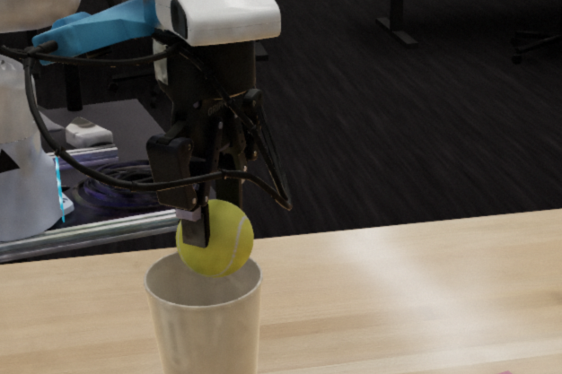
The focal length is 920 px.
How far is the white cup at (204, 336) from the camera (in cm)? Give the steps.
Physical span ≈ 8.6 cm
Opposite edges: (155, 334), (258, 340)
Span in the image = √((258 - 155)² + (340 - 334)²) = 103 px
Depth = focal length · physical span / span in the image = 920 · 8.6 / 103 = 76.8 cm
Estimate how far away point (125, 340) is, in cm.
89.5
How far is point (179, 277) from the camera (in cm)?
81.1
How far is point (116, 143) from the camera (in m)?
1.637
